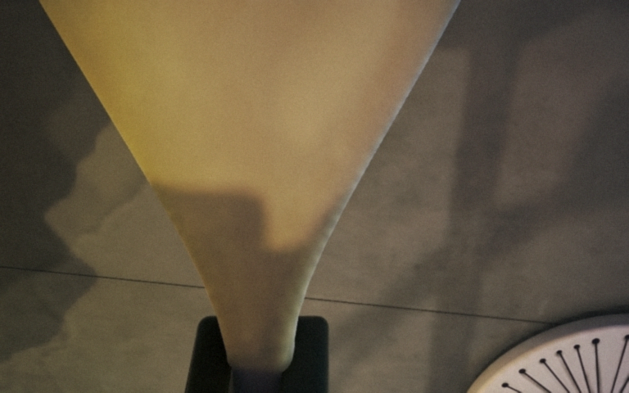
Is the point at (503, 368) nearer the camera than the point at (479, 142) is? nope
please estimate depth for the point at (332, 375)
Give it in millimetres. 261 mm
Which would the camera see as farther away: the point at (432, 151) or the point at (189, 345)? the point at (189, 345)
